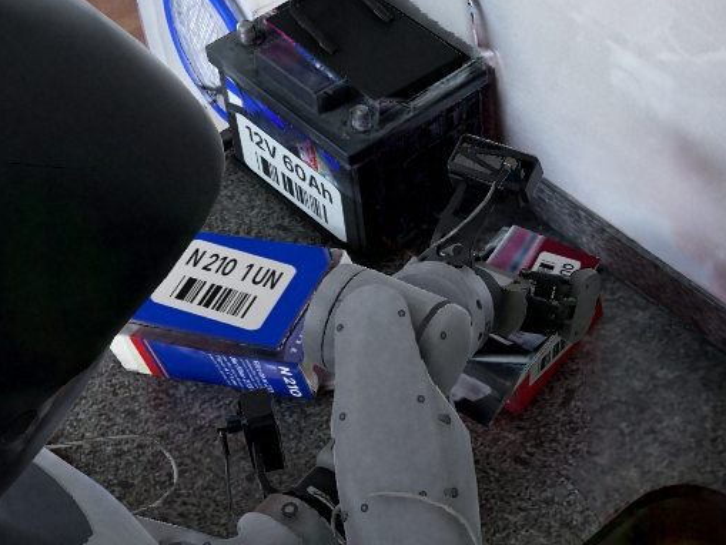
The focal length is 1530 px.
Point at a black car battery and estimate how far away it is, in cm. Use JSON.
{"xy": [370, 174], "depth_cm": 142.2}
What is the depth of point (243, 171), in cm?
158.2
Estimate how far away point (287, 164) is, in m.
1.499
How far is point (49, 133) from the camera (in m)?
0.539
